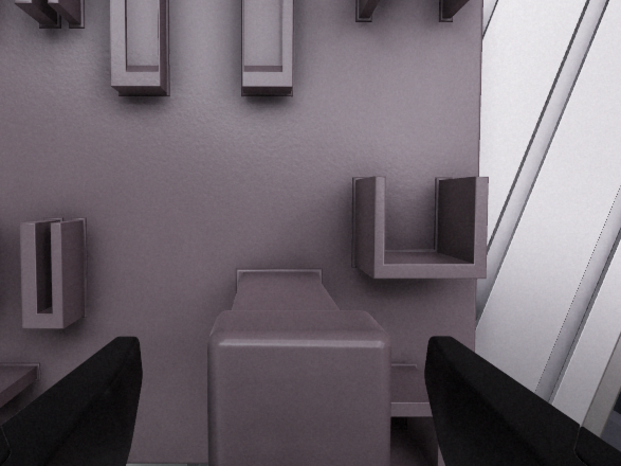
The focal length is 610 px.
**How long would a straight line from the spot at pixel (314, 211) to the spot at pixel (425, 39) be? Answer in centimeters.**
That's roughly 7.7 cm.

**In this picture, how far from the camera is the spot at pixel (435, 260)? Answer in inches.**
Estimated at 8.2 in.

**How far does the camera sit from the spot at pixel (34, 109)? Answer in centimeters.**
Estimated at 22.4 cm.

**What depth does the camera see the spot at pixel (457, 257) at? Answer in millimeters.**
About 213 mm.

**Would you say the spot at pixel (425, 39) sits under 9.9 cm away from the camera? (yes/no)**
No

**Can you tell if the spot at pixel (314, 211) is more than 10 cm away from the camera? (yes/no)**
Yes

